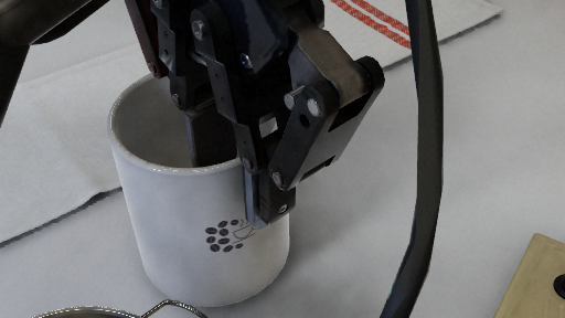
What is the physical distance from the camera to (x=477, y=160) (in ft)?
1.346

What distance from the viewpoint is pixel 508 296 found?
0.300 meters

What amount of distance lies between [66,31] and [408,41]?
42.2 cm

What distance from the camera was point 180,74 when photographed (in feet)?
0.837

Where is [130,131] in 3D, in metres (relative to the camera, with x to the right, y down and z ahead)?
(-0.074, -0.013, 0.319)

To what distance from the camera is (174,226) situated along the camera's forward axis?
0.292m

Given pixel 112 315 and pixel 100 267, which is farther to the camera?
pixel 100 267

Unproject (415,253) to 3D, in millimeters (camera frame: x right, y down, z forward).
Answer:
(24, 17, 117)

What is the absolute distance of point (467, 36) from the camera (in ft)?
1.688

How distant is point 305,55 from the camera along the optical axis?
197 millimetres

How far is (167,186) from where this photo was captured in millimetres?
274

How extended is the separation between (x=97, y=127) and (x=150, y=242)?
6.01 inches

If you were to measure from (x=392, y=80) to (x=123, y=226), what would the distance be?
0.724 ft

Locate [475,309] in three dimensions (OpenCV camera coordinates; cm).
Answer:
(9.7, 7.6, 33.0)

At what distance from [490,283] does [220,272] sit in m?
0.142

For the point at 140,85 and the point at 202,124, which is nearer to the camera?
the point at 202,124

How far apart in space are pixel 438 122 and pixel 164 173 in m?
0.169

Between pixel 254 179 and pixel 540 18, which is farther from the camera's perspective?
pixel 540 18

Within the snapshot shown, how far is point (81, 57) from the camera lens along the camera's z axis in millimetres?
505

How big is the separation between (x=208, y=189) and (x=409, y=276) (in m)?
0.168

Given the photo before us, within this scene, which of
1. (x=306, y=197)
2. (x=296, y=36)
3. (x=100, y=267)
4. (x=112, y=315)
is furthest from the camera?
(x=306, y=197)

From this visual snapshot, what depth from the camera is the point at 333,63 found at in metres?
0.197

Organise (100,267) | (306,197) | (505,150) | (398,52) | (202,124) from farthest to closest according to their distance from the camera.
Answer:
(398,52) > (505,150) > (306,197) > (100,267) > (202,124)
